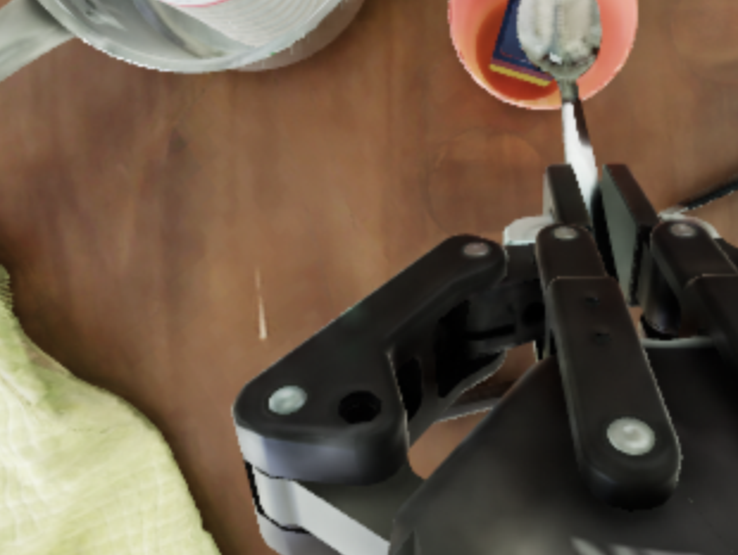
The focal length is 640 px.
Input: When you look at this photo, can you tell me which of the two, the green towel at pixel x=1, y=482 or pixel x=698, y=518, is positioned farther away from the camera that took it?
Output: Probably the green towel at pixel x=1, y=482.
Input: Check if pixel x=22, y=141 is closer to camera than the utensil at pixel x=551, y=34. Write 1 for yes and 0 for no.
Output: 0
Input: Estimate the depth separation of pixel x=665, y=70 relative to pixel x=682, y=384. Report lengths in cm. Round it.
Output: Approximately 22 centimeters.
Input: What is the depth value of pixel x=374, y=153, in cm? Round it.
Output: Its depth is about 34 centimeters.
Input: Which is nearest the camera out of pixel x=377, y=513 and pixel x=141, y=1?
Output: It looks like pixel x=377, y=513 is nearer.
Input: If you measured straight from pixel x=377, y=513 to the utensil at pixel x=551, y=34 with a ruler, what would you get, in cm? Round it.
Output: That's roughly 18 centimeters.
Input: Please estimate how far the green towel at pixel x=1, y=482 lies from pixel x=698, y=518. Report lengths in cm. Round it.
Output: Somewhere around 37 centimeters.
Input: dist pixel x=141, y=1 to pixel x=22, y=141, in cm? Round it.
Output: ~10 centimeters
